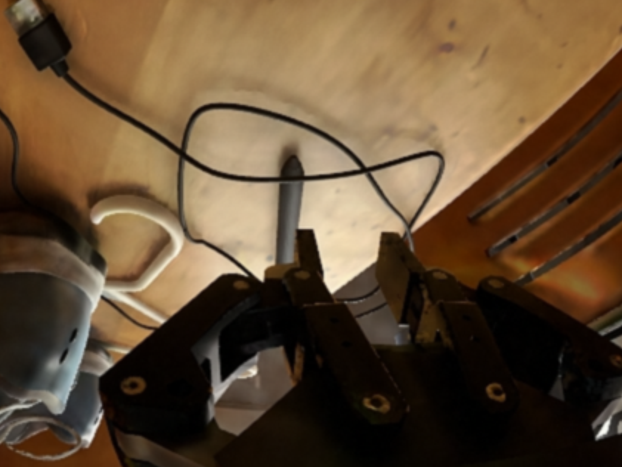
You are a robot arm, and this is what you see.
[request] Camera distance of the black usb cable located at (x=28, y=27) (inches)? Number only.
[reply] 4.4
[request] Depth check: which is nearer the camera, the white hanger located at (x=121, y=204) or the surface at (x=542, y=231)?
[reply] white hanger located at (x=121, y=204)
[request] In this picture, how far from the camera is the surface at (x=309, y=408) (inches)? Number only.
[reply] 3.1
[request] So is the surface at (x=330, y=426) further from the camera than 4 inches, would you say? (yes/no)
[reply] No
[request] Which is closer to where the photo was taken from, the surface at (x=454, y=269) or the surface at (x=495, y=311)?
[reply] surface at (x=495, y=311)
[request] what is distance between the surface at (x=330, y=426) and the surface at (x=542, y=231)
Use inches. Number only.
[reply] 13.1
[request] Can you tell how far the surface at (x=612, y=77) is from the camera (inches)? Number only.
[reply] 11.2
